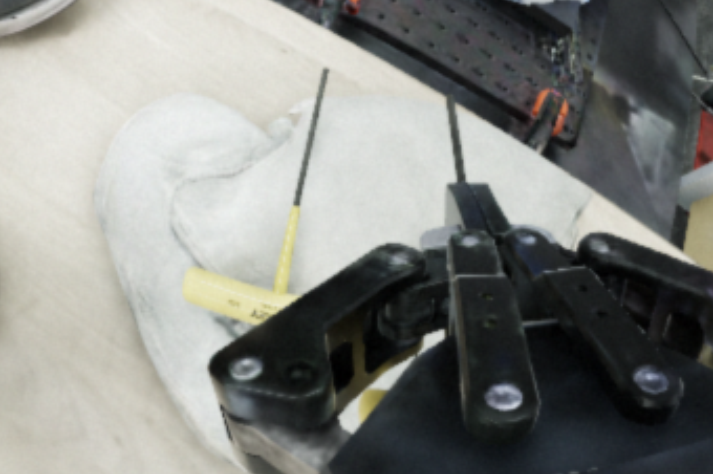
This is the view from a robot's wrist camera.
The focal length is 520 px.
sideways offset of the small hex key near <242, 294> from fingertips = 83 millimeters to the left
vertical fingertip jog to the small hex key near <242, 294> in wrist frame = 44 millimeters down
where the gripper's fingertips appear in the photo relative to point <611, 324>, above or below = above
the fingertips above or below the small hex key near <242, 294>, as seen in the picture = above
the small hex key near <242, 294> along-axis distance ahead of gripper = 14 millimeters
